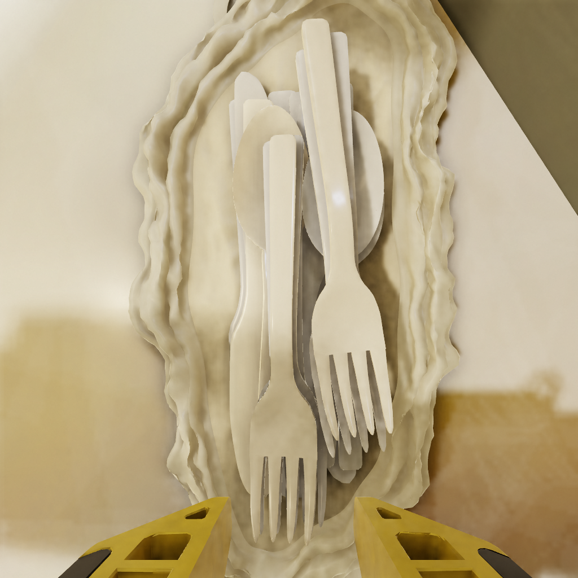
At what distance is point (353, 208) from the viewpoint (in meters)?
0.107

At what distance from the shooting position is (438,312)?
0.125m

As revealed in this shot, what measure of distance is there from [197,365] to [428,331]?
0.321 feet

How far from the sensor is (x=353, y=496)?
137 mm

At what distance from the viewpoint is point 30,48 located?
0.471 ft

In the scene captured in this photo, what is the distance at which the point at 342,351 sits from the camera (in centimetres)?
10.5

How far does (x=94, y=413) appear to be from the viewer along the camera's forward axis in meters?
0.144

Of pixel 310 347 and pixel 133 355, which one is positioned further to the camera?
pixel 133 355

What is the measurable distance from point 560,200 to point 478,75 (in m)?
0.066

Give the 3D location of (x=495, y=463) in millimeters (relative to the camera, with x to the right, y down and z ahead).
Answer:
(92, 78, 140)

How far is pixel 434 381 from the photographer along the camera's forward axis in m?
0.127

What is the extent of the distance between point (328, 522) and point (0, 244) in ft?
0.634

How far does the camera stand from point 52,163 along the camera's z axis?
0.144m

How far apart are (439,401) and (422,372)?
0.023 metres

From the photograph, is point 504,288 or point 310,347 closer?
point 310,347

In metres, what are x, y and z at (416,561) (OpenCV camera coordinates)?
(0.026, 0.056, 0.065)
